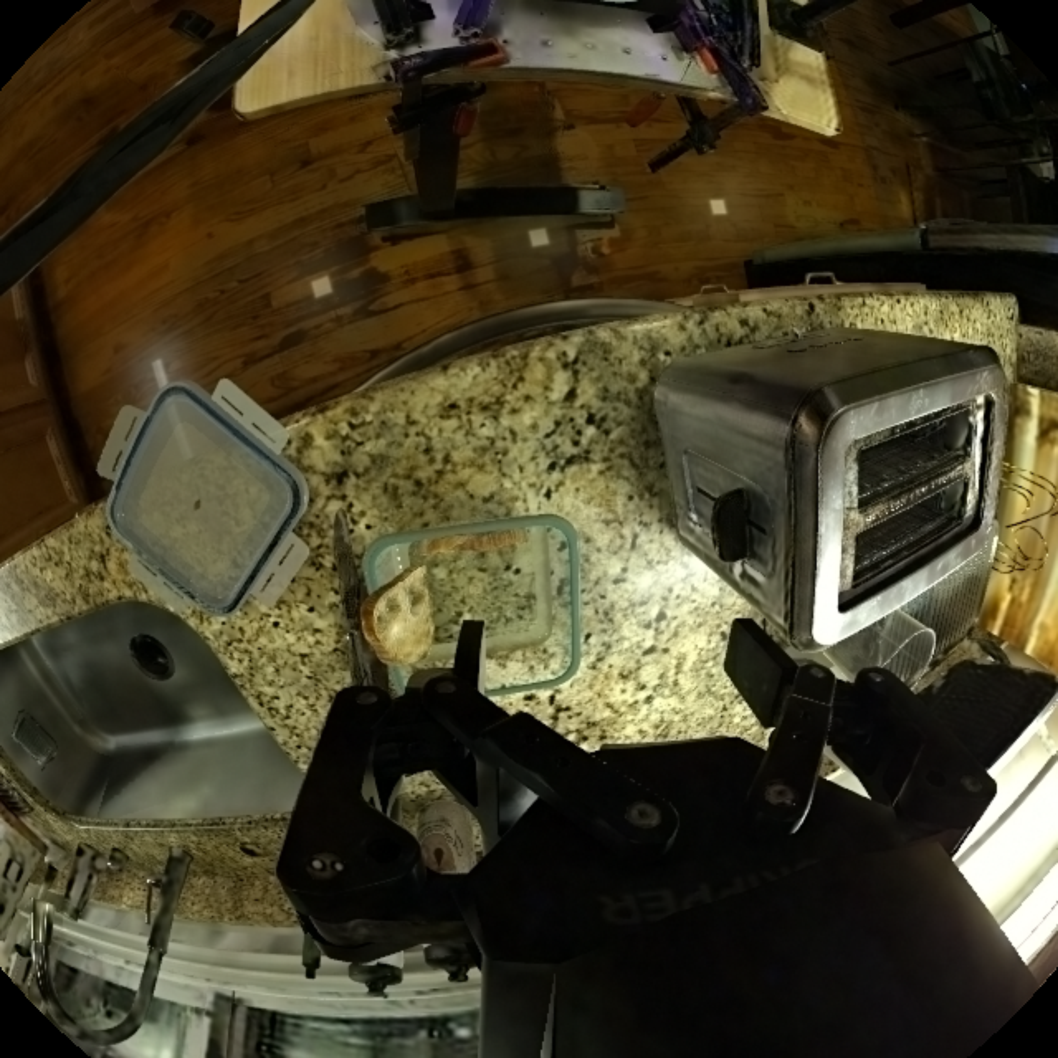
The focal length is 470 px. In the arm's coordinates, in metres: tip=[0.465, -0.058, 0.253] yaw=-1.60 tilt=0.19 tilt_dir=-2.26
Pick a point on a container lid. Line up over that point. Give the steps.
Container lid: pixel (247, 506)
Where the gripper would land: (512, 463)
Gap right in the picture ≈ -0.229 m
Gap up in the picture ≈ -0.027 m
Picture right, in the arm's axes = (cos(yaw), sin(yaw)) = (cos(-1.60), sin(-1.60)) = (-0.029, -1.000)
Picture up, in the arm's axes = (-sin(yaw), cos(yaw)) = (1.000, -0.029)
Move = gap right × picture right + gap up × picture up = -0.229 × (-0.029, -1.000) + (-0.027) × (1.000, -0.029) = (-0.020, 0.230) m
Goal = tip + move = (0.465, -0.058) + (-0.020, 0.230) = (0.445, 0.172) m
Distance to move = √((-0.020)² + 0.230²) = 0.231 m
Lined up before moving (within 0.02 m)? 0.231 ≥ 0.02, so no
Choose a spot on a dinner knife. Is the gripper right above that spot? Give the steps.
Dinner knife: pixel (346, 554)
Where the gripper would land: (512, 463)
Gap right in the picture ≈ -0.144 m
Gap up in the picture ≈ -0.075 m
Picture right, in the arm's axes = (cos(yaw), sin(yaw)) = (cos(-1.60), sin(-1.60)) = (-0.029, -1.000)
Picture up, in the arm's axes = (-sin(yaw), cos(yaw)) = (1.000, -0.029)
Move = gap right × picture right + gap up × picture up = -0.144 × (-0.029, -1.000) + (-0.075) × (1.000, -0.029) = (-0.071, 0.146) m
Goal = tip + move = (0.465, -0.058) + (-0.071, 0.146) = (0.394, 0.088) m
Distance to move = √((-0.071)² + 0.146²) = 0.162 m
Lined up (within 0.02 m)? 0.162 ≥ 0.02, so no
